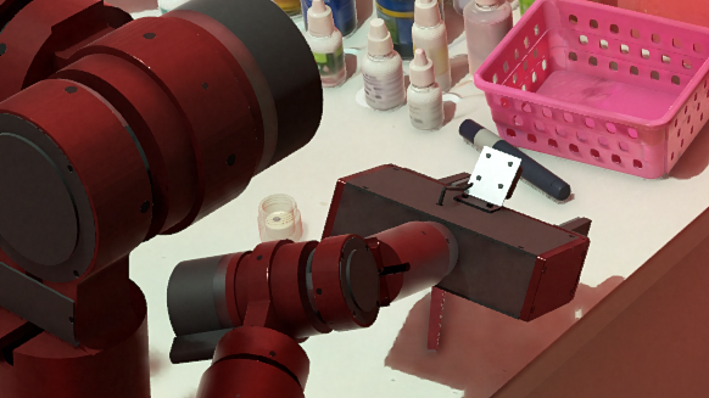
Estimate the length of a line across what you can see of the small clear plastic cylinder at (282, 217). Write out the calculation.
Physical span ≈ 3.0 cm
Edge pixels: (257, 217), (300, 217)
Apparent span = 300 - 257 = 43 px
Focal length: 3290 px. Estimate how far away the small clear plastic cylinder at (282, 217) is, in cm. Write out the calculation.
Depth = focal length × physical span / apparent span = 3290 × 3.0 / 43 = 229.5 cm
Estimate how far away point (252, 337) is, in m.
1.92
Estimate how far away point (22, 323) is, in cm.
168.1
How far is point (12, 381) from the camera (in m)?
1.67
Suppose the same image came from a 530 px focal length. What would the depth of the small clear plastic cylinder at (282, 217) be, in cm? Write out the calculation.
Depth = focal length × physical span / apparent span = 530 × 3.0 / 43 = 37.0 cm
